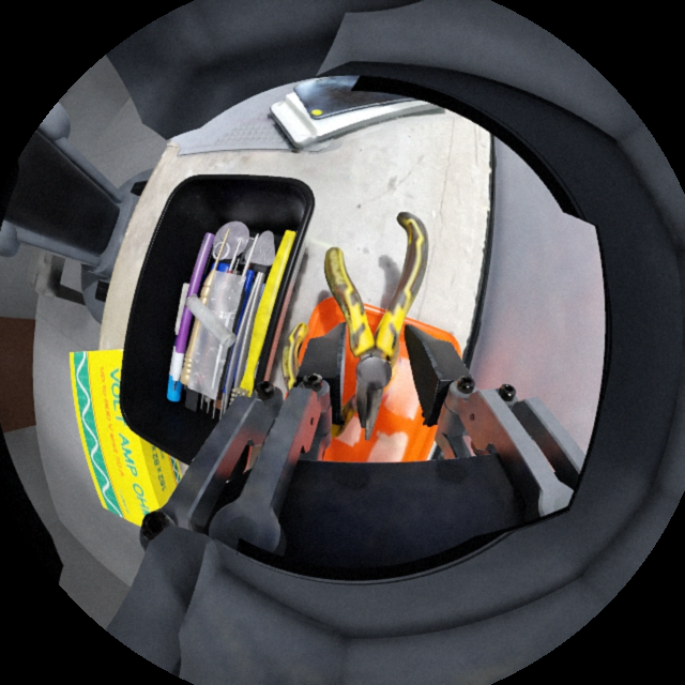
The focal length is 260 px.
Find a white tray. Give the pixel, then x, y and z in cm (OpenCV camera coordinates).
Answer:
(306, 136), at (-3.3, -18.8, 18.1)

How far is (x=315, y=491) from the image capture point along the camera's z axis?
4.1 cm

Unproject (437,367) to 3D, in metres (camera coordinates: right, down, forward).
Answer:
(0.031, 0.008, 0.081)

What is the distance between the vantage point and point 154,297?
152 millimetres

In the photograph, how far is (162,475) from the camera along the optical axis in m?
0.171

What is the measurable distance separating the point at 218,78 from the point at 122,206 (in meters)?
0.798

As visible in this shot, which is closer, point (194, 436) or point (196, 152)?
point (194, 436)

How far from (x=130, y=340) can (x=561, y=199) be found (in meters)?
0.210

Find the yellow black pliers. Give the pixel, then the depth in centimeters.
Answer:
[360, 337], 12.5 centimeters

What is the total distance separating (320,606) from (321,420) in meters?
0.061

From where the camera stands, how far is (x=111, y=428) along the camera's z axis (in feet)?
0.513

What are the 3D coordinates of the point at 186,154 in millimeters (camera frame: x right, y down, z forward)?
(-179, -216, 201)

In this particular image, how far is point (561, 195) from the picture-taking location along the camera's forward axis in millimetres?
10

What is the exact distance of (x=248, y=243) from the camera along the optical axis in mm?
192

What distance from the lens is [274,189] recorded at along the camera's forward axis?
0.141 meters

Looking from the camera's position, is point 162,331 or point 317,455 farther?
point 162,331

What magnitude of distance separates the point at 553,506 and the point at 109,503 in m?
0.355

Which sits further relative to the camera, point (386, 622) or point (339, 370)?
point (339, 370)

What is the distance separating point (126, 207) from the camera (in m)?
0.436
